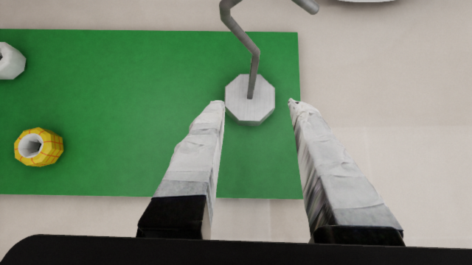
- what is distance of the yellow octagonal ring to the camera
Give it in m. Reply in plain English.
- 0.187 meters, roughly.
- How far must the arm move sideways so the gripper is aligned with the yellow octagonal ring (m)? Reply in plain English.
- Approximately 0.153 meters left.
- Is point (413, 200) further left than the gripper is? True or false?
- False.
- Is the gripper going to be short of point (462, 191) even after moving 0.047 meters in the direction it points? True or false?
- False.
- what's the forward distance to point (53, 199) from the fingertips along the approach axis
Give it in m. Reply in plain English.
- About 0.007 meters, forward only.
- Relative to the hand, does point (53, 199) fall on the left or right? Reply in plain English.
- I'd say left.
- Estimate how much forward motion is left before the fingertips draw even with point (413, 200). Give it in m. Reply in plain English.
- Approximately 0.015 meters.
